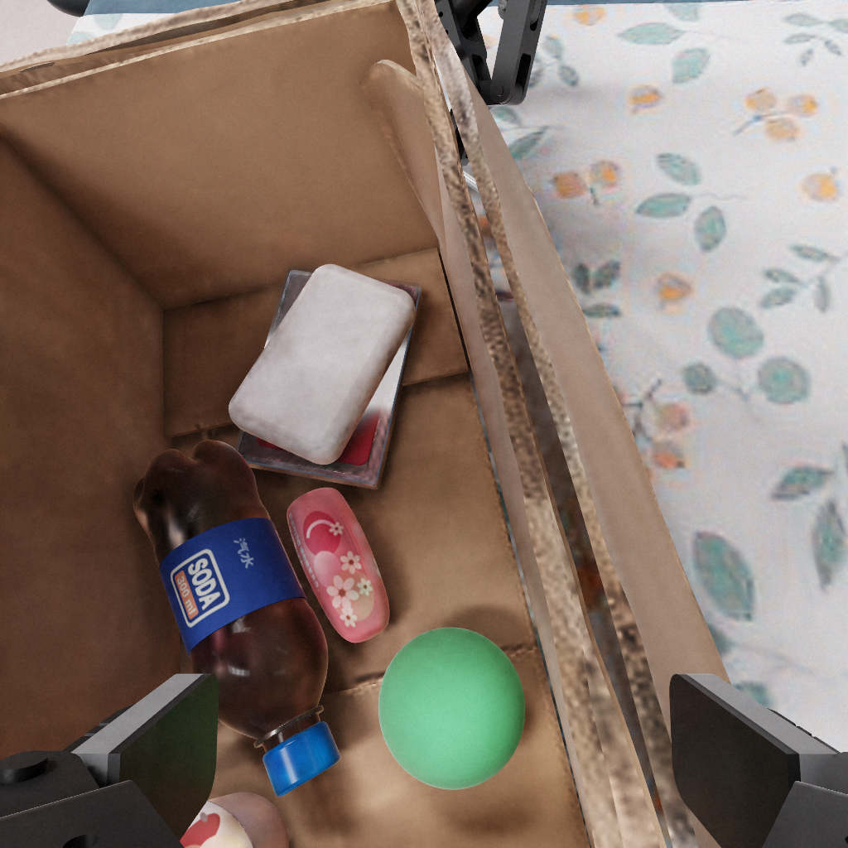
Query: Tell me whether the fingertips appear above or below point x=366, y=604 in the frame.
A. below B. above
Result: A. below
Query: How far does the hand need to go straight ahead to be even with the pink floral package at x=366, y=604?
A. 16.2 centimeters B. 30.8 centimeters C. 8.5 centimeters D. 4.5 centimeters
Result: A. 16.2 centimeters
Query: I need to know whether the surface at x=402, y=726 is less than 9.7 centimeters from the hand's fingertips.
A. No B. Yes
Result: A. No
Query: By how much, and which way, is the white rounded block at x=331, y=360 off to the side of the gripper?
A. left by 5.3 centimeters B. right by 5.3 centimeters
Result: A. left by 5.3 centimeters
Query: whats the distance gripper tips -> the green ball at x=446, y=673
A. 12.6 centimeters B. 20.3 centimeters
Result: A. 12.6 centimeters
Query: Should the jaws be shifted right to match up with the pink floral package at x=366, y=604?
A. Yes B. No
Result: B. No
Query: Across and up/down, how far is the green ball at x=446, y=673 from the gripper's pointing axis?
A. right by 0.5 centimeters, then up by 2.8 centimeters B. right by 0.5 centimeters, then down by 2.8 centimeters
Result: B. right by 0.5 centimeters, then down by 2.8 centimeters
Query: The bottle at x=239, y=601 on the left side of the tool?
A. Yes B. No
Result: A. Yes
